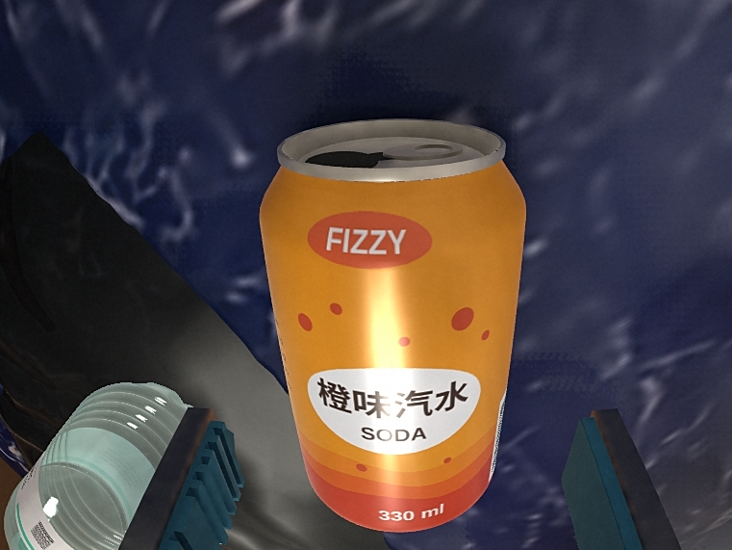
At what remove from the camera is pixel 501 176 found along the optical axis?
0.105m

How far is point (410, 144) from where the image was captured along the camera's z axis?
0.418ft

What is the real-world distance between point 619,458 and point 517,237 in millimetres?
52

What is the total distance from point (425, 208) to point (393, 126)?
0.177ft

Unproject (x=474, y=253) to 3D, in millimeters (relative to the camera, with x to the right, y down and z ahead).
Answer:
(21, -4, 96)

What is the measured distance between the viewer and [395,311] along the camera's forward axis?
0.098m

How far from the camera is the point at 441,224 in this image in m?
0.093

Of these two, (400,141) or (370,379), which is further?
(400,141)

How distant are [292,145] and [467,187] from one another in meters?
0.049

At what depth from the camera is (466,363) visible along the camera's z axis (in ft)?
0.356

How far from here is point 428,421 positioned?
4.46 inches

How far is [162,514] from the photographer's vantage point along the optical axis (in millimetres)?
75

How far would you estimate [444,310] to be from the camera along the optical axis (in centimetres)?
9.9

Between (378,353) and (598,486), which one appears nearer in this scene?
(598,486)

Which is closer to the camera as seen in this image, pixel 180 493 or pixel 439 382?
pixel 180 493

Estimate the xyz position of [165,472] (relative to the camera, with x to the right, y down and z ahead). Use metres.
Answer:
(-0.038, 0.037, 0.084)

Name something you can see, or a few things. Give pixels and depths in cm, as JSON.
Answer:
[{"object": "orange soda can", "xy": [421, 409], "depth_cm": 11.1}]
